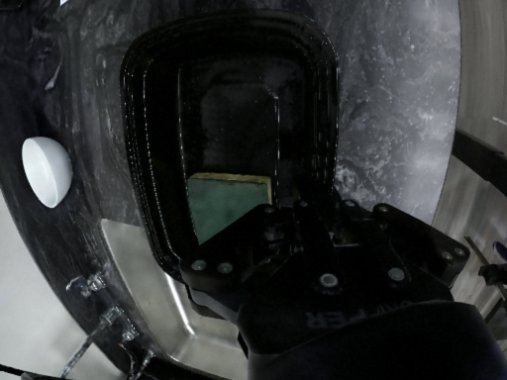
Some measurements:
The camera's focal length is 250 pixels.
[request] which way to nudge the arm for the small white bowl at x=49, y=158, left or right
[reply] left
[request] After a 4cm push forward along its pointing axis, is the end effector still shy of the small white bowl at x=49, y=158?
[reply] yes
